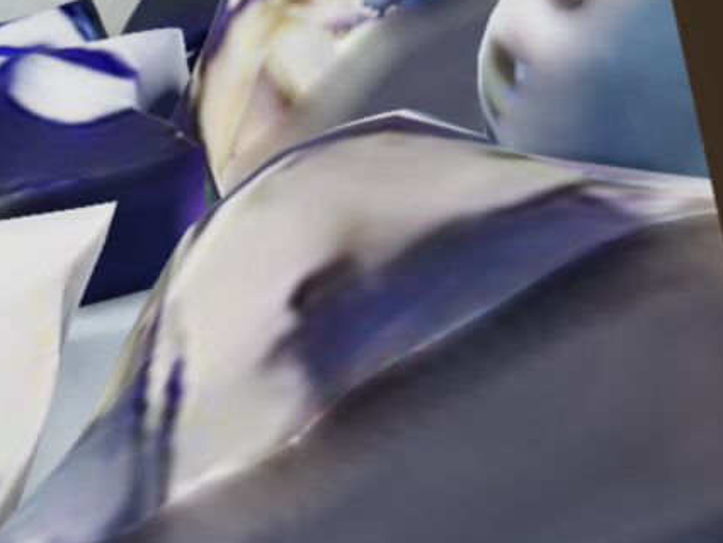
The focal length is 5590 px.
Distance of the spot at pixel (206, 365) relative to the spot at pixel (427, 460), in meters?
0.19

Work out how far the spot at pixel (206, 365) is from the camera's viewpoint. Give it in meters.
3.53

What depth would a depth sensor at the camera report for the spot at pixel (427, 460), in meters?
3.40

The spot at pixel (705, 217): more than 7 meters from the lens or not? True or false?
false

